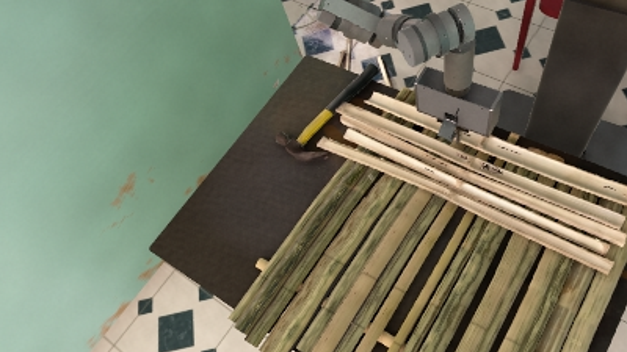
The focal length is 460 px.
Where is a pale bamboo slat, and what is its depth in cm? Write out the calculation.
Location: (367, 116)
Opposite edges: (338, 107), (623, 223)
Apparent size = sqrt((623 - 338)^2 + (223 - 107)^2) = 308 px
Physical size ≈ 64.7 cm
Distance = focal length * physical size / apparent size = 460 * 64.7 / 308 = 96.6 cm
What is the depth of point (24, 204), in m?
1.081
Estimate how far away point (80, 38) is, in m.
1.013
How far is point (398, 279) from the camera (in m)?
0.893
